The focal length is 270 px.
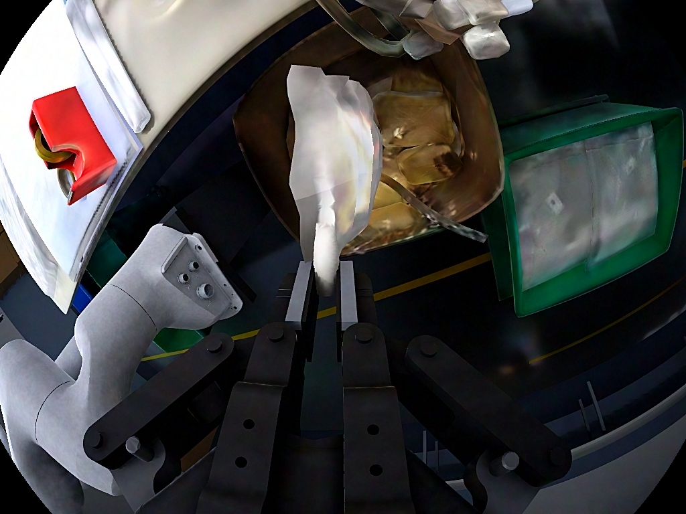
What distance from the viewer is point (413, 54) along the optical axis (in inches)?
7.92

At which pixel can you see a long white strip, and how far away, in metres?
(128, 104), 0.251 metres

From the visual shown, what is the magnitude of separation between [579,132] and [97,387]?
3.218ft

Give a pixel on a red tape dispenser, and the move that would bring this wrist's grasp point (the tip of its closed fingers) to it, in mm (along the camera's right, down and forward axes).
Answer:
(79, 146), offset (-410, -188, 136)

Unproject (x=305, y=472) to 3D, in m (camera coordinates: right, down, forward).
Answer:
(-0.008, 0.045, 0.043)

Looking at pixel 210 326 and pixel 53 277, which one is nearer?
pixel 53 277

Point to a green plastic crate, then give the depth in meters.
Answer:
[538,136], 0.553 meters

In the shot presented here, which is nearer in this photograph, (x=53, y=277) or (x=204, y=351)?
(x=204, y=351)

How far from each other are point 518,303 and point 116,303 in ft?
3.296

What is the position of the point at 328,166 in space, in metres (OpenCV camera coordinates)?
(-0.006, -0.041, 0.115)

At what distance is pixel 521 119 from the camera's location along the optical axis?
2.441ft

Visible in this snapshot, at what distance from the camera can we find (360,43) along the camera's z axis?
459 millimetres

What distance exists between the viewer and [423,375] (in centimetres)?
6.4

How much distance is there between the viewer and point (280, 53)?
0.801 m

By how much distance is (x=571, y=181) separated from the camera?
1.875 ft

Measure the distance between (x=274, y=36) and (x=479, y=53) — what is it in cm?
98.5

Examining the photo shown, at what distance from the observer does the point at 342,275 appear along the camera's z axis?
0.332ft

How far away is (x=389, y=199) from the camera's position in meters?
0.562

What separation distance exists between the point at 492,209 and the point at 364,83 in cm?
48.2

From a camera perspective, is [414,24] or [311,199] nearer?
[311,199]
